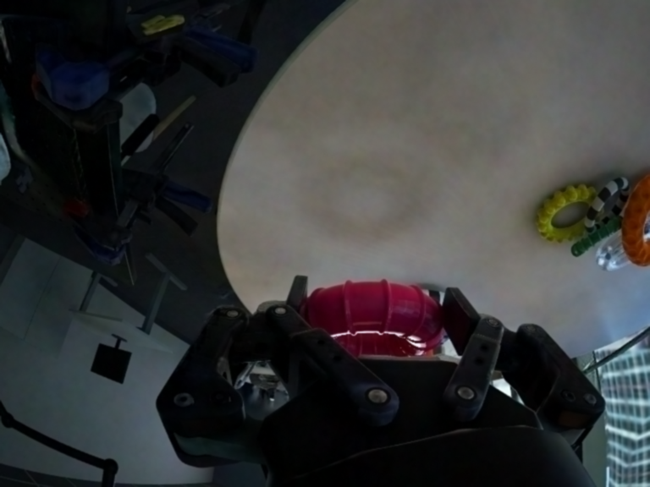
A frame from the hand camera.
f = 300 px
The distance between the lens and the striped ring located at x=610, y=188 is 6.2 inches.
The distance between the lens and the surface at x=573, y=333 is 17.4 inches.
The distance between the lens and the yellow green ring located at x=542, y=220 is 8.2 inches.
